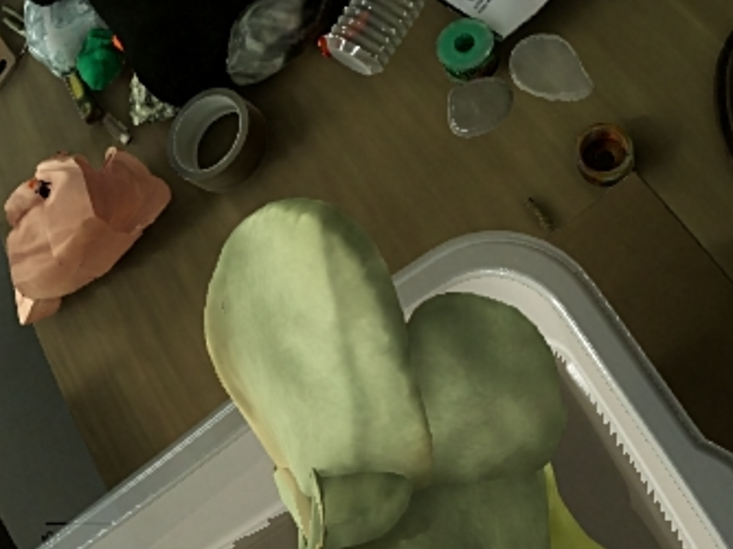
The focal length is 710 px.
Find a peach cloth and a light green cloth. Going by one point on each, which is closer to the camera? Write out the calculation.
Peach cloth: pixel (82, 207), depth ≈ 58.4 cm
Light green cloth: pixel (306, 356), depth ≈ 19.8 cm
Depths: 19.8 < 58.4
Closer to the camera: light green cloth
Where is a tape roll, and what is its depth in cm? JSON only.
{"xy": [183, 146], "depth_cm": 64.7}
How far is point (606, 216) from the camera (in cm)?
29.8
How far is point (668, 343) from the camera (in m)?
0.284
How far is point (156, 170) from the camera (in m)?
0.682
